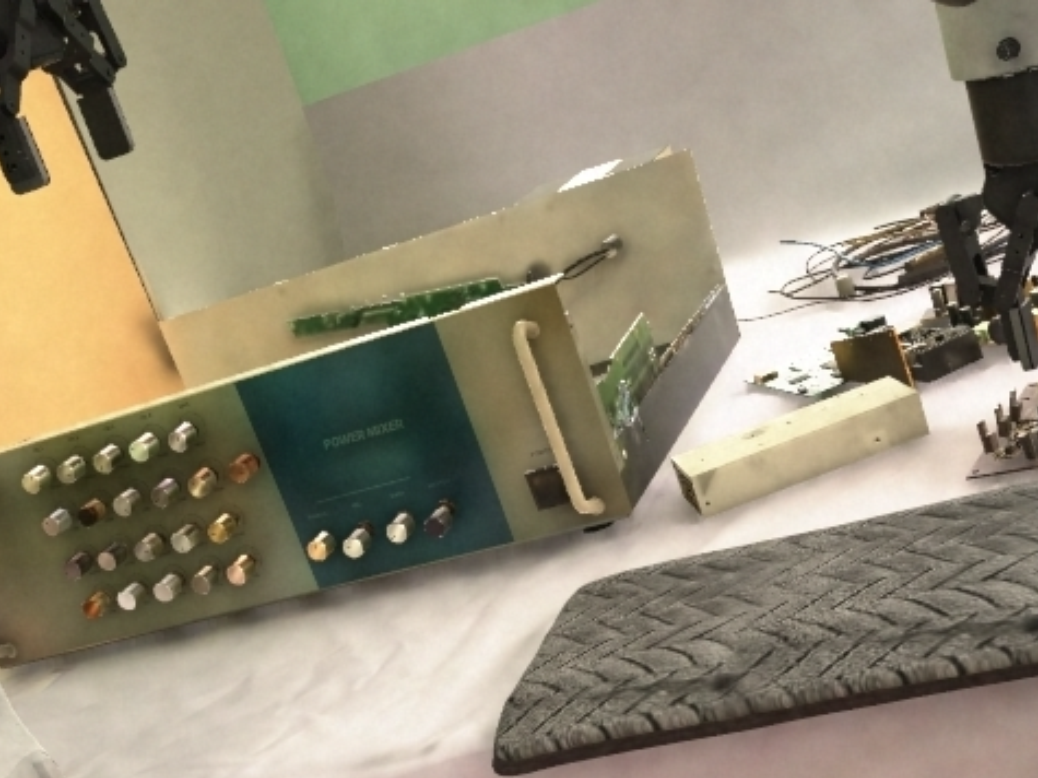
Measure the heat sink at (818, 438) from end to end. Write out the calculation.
True size: about 14.8 cm
Edges: (682, 490), (922, 400)
Size in pixels = sqrt((922 - 682)^2 + (490 - 400)^2) = 256 px
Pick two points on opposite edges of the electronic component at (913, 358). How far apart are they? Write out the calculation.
True size: about 9.6 cm
Edges: (834, 358), (978, 358)
Size in pixels = 978 - 834 = 144 px
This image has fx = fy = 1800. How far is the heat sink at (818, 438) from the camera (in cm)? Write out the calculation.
Distance = focal length * true size / size in pixels = 1800 * 14.8 / 256 = 104.1 cm
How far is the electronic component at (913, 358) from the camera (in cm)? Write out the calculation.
Distance = focal length * true size / size in pixels = 1800 * 9.6 / 144 = 120.0 cm
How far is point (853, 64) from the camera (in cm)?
175.5
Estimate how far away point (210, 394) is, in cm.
111.0
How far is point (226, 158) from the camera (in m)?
1.805
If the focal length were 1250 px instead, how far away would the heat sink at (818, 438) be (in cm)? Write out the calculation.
Distance = focal length * true size / size in pixels = 1250 * 14.8 / 256 = 72.3 cm
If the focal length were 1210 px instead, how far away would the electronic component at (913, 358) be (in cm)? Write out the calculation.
Distance = focal length * true size / size in pixels = 1210 * 9.6 / 144 = 80.7 cm
